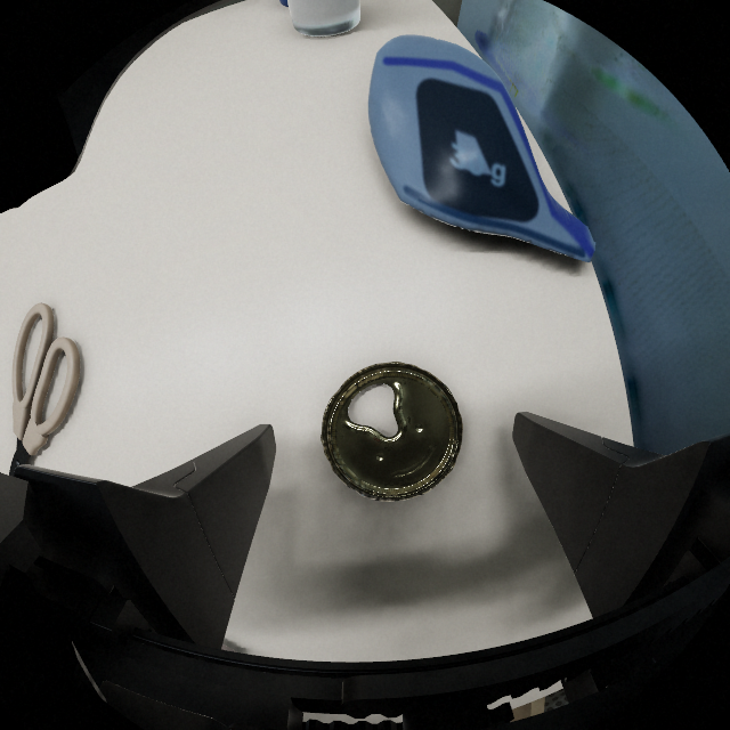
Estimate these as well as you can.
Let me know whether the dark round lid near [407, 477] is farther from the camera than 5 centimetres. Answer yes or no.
Yes.
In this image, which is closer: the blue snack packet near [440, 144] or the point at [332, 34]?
The blue snack packet near [440, 144].
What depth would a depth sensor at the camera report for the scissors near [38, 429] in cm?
12.5 centimetres.
